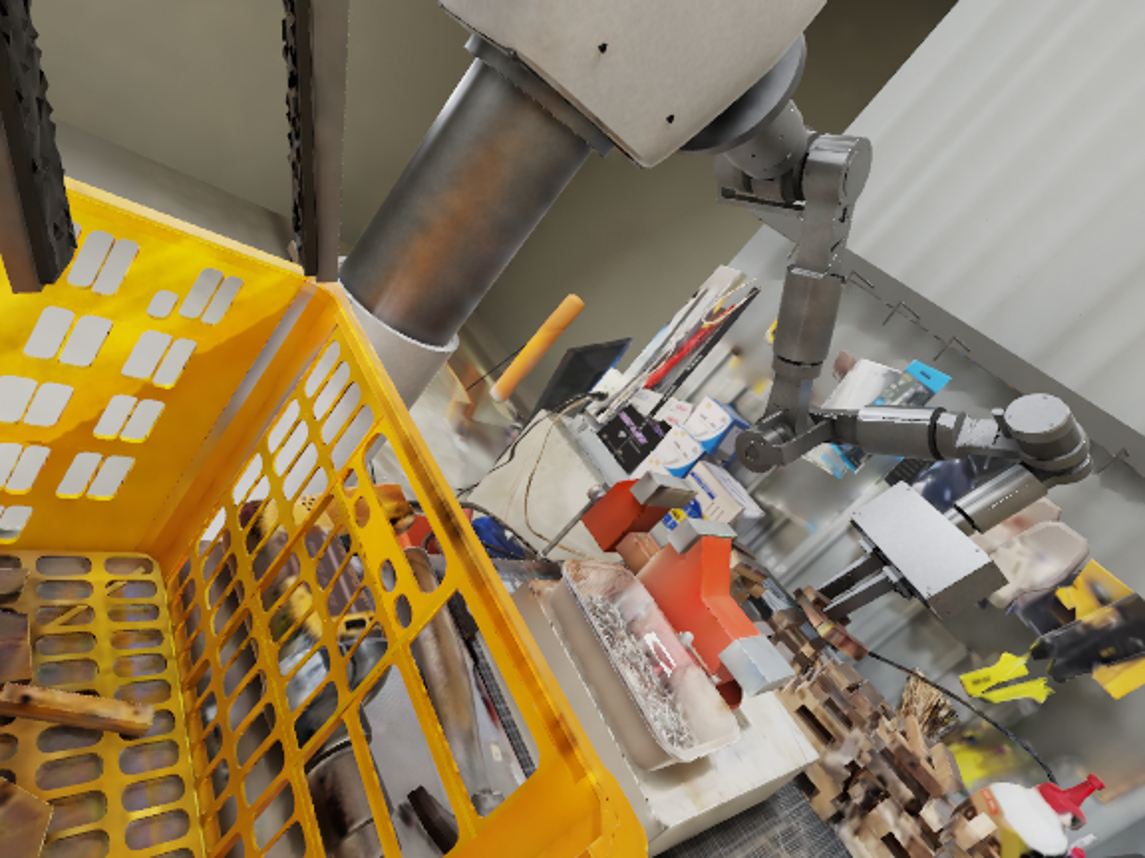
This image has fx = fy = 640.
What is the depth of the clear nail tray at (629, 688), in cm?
46.7
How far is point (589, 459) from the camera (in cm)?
140.1
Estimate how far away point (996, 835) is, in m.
0.632
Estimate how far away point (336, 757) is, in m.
0.350
